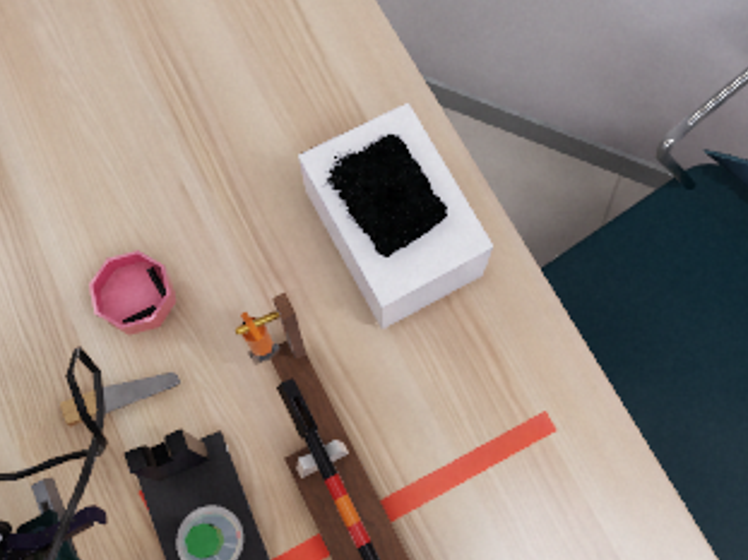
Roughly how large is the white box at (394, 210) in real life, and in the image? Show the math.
Physical span ≈ 16.6 cm
Opposite edges: (350, 130), (442, 296)
Apparent span = √((442 - 350)² + (296 - 130)²) = 190 px
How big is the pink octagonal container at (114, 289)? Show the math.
Physical span ≈ 7.2 cm
Opposite edges: (98, 269), (166, 314)
Apparent span = √((166 - 98)² + (314 - 269)²) = 82 px
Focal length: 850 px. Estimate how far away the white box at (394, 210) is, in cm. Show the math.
Distance from the camera = focal length · physical span / apparent span = 850 · 16.6 / 190 = 74.3 cm
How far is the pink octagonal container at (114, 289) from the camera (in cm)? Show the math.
Distance from the camera = focal length · physical span / apparent span = 850 · 7.2 / 82 = 74.6 cm
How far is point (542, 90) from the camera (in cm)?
145.9
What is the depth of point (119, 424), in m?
0.725
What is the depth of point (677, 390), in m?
1.112
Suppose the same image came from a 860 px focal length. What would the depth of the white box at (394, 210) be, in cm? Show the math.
Distance from the camera = focal length · physical span / apparent span = 860 · 16.6 / 190 = 75.1 cm
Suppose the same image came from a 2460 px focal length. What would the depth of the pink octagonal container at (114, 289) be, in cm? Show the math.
Distance from the camera = focal length · physical span / apparent span = 2460 · 7.2 / 82 = 216.0 cm
